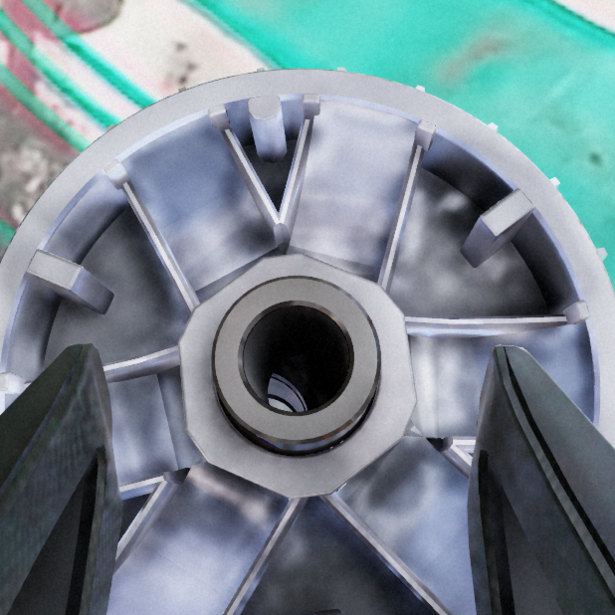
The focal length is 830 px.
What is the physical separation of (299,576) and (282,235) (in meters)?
0.061

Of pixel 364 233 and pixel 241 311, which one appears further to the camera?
pixel 364 233

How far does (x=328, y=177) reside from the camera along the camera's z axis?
0.500 ft

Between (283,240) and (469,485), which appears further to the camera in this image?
(283,240)

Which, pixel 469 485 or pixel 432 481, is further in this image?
pixel 432 481

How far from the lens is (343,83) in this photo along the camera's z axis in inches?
5.55

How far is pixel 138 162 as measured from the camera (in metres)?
0.143

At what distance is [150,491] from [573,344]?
0.076 meters

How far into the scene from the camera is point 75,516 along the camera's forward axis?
95mm

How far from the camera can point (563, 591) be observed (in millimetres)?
71

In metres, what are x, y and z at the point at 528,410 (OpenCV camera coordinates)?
(0.023, 0.011, 0.086)

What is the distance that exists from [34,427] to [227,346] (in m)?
0.039

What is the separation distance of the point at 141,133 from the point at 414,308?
5.9 centimetres

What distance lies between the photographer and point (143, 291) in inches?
6.18

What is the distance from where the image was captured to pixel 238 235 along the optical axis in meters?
0.156

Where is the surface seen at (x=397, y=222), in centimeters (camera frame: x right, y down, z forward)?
(1.6, -1.5, 14.6)

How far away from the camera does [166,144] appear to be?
0.470ft
